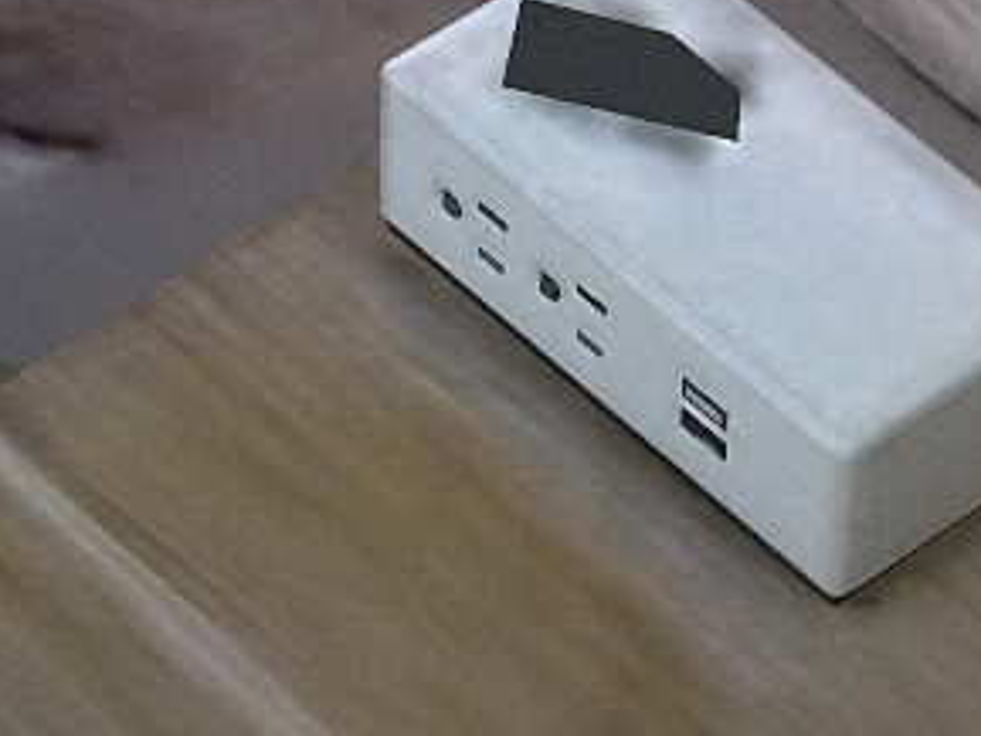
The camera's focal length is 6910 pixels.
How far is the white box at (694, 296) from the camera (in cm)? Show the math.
Physical size ≈ 8.2 cm
Endpoints: (598, 410), (865, 98)
Apparent size = √((865 − 598)² + (410 − 98)²) = 411 px
Depth = focal length × physical size / apparent size = 6910 × 8.2 / 411 = 137.9 cm
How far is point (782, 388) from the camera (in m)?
1.324
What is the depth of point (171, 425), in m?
1.379
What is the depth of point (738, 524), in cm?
136.1
